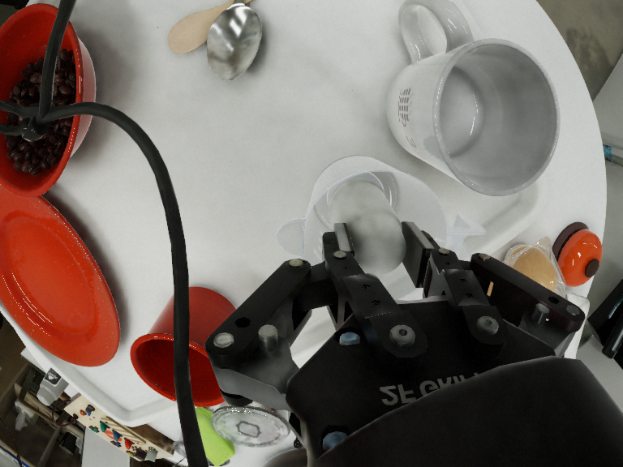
Report fingertip-to-metal spoon at 239,27 range. Give it in mm.
175 millimeters
How far do I need to slide sideways to line up with the wooden spoon at 180,42? Give it in mm.
left by 132 millimeters
How much further along its pointing direction must the tool tip go to reach the level of the wooden spoon at 180,42? Give it in mm.
71 millimeters
